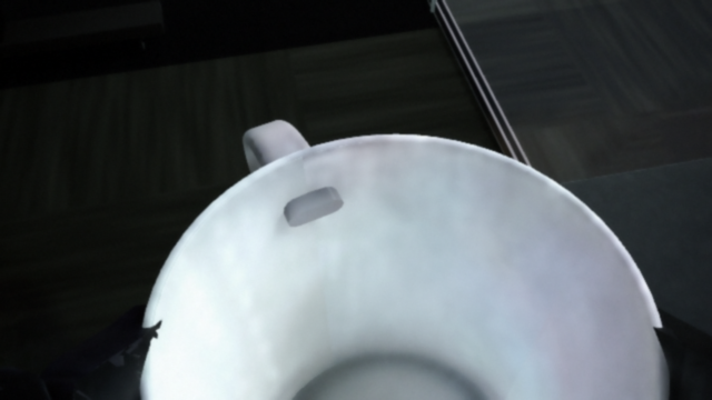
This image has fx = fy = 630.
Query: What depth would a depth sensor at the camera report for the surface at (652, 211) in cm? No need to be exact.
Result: 21 cm
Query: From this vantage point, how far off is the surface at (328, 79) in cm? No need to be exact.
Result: 112 cm
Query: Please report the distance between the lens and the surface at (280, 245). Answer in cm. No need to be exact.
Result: 12 cm
